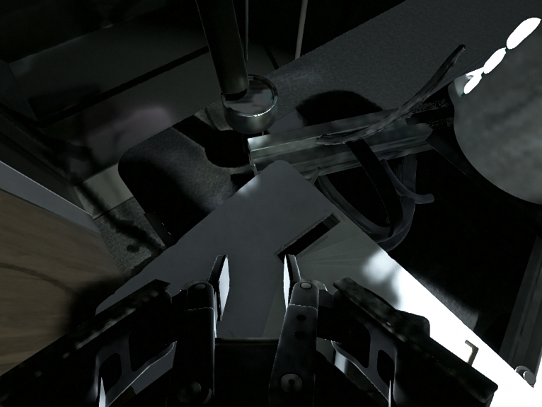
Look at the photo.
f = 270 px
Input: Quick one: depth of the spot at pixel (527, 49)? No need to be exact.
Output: The camera is 21 centimetres from the spot at pixel (527, 49).
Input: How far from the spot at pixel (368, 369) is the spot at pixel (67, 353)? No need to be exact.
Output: I'd say 10 centimetres.
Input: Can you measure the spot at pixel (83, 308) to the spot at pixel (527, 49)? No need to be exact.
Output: Approximately 98 centimetres.
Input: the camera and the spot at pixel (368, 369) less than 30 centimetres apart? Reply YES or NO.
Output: YES
